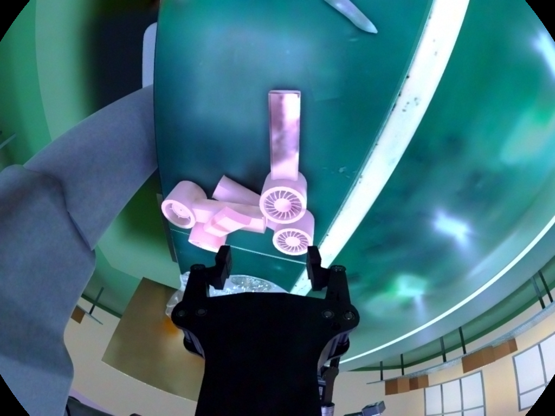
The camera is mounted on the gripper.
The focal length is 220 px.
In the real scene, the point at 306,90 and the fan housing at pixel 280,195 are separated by 13.2 centimeters, point to point.
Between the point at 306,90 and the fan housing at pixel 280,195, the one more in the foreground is the point at 306,90.
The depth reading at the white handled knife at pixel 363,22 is 16.0 centimeters.
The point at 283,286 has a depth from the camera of 52.3 centimeters.
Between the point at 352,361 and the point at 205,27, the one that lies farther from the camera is the point at 352,361.
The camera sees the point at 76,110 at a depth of 98.0 centimeters.
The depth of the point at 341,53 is 19.1 centimeters.
